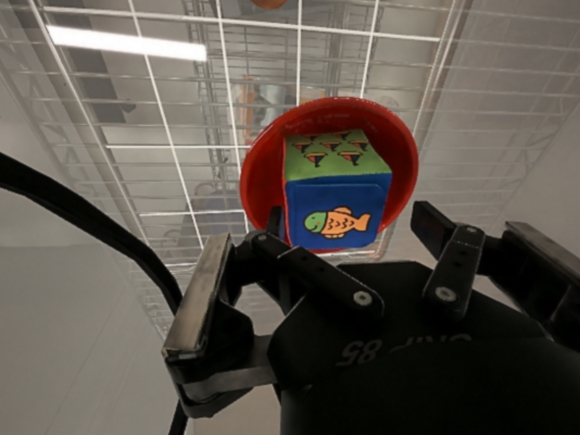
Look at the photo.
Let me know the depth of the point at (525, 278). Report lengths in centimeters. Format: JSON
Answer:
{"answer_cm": 10.8}
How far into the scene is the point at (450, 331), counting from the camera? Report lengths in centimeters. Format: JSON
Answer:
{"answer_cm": 6.9}
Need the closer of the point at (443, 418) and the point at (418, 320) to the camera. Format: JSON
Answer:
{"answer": "point at (443, 418)"}
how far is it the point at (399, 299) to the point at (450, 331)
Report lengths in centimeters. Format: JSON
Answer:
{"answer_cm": 1.6}
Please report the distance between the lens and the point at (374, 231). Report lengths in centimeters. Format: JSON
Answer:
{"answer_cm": 19.3}
